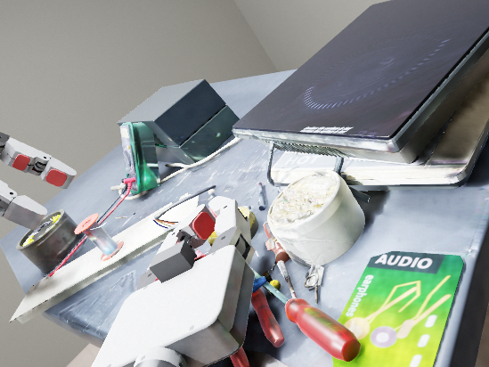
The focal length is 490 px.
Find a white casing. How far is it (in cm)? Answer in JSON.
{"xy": [150, 232], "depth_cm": 80.9}
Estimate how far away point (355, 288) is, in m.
0.488
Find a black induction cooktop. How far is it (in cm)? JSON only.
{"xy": [348, 103], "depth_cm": 55.3}
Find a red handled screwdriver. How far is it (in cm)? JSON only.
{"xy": [343, 347], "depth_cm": 41.2}
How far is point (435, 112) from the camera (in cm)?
49.8
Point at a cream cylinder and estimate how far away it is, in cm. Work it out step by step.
Position in the image: (320, 199)
Edge pixels: (279, 243), (352, 195)
Apparent size = √((352 - 279)² + (243 - 195)²) = 87 px
Real size ≈ 9.8 cm
Depth = focal length × real size / apparent size = 490 × 9.8 / 87 = 55.2 cm
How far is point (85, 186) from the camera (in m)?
1.319
